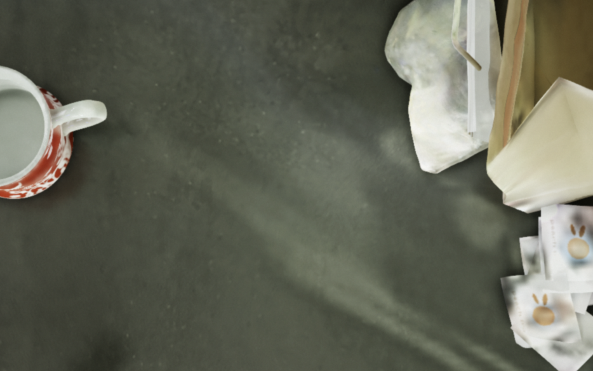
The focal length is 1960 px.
Give me the direct distance from the packet at pixel (579, 236) to the small packets at pixel (554, 354). Answer in m.
=> 0.09 m
Camera-to-red cup at pixel (2, 114) range? Answer in m.
=> 1.55 m
What distance is there between the spot at (314, 107) and the red cup at pixel (2, 114)? Answer in m.
=> 0.25 m
Along the viewing direction, how far away is the packet at pixel (579, 236)? Answer in m.
=> 1.50 m
Estimate how far from the lens the small packets at pixel (554, 354) is. Answer in m.
=> 1.50 m
